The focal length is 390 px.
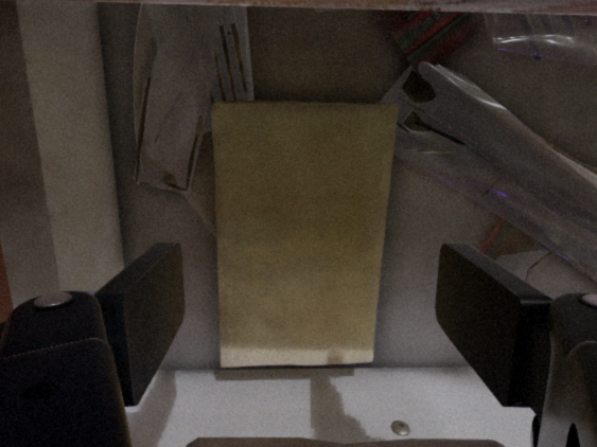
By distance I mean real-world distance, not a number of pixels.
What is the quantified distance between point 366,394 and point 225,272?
0.091 metres

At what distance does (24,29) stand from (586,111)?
0.709 feet

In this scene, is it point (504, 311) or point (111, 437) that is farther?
point (504, 311)

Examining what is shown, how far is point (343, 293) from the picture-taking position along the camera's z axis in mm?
167

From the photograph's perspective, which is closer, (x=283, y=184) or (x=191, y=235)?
(x=283, y=184)

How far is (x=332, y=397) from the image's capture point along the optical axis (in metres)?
0.183

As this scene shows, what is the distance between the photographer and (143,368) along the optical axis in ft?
0.244

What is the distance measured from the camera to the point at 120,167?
6.70 inches

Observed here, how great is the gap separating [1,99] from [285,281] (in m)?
0.113

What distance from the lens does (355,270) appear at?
0.164m

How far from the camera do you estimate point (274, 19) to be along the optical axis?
0.158 meters

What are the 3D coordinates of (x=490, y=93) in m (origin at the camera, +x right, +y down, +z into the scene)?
(0.083, -0.056, 0.171)

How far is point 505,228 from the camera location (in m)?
0.187

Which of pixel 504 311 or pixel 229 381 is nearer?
pixel 504 311

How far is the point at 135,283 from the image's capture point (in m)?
0.071

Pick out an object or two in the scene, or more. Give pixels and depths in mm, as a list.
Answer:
- yellow sponge (306, 251): 160 mm

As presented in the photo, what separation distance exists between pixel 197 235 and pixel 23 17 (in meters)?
0.101

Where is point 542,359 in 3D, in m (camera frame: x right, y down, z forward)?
(0.039, 0.022, 0.063)
